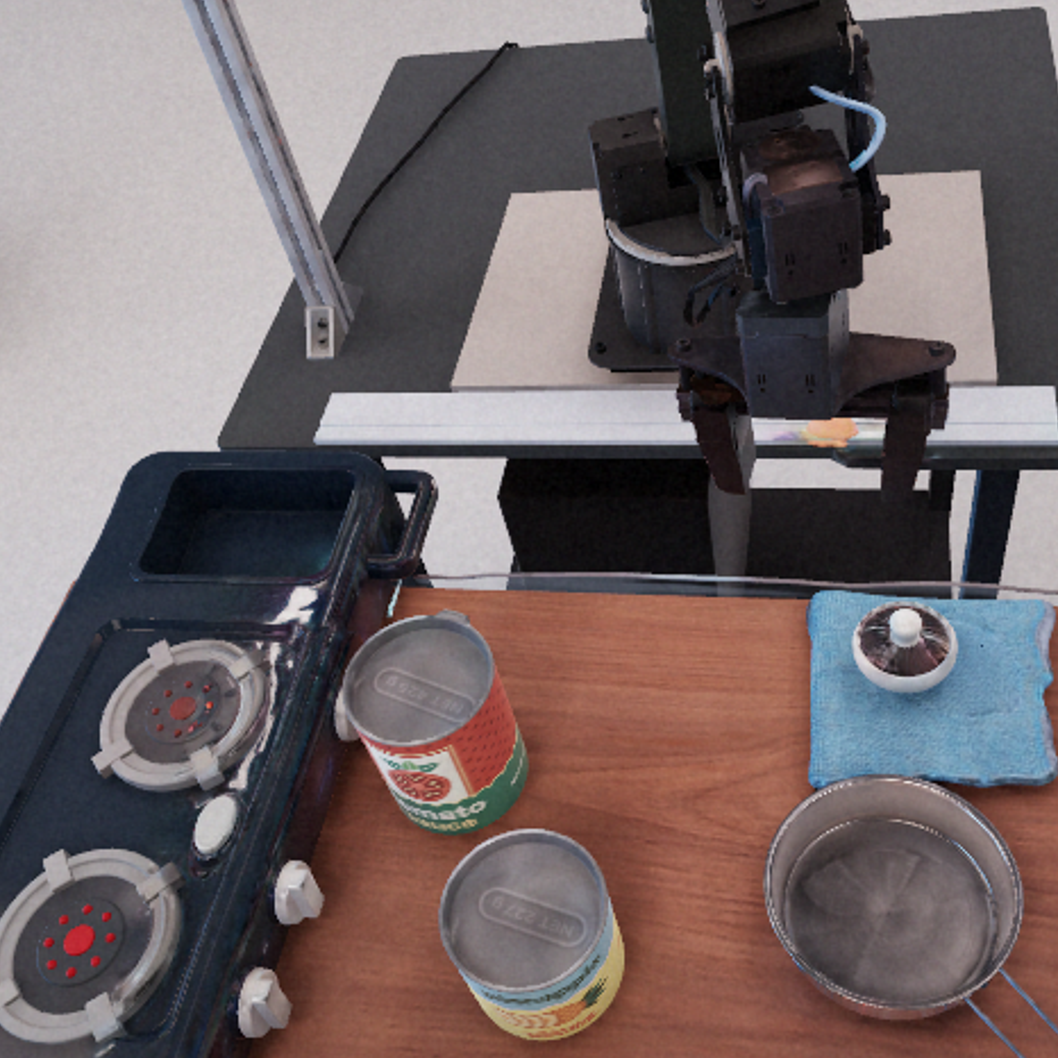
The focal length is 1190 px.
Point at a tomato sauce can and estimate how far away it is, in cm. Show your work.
Position in the image: (398, 700)
Endpoints: (390, 624), (489, 824)
Span in pixels = √((489 - 390)² + (824 - 624)²) = 223 px
Physical span ≈ 10.2 cm
Depth = focal length · physical span / span in pixels = 1190 · 10.2 / 223 = 54.4 cm
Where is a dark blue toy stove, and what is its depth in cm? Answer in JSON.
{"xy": [10, 986], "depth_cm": 48.0}
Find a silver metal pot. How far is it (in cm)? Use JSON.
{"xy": [875, 868], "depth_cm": 50.1}
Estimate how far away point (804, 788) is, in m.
0.531
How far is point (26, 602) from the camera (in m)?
1.699
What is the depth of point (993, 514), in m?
0.832
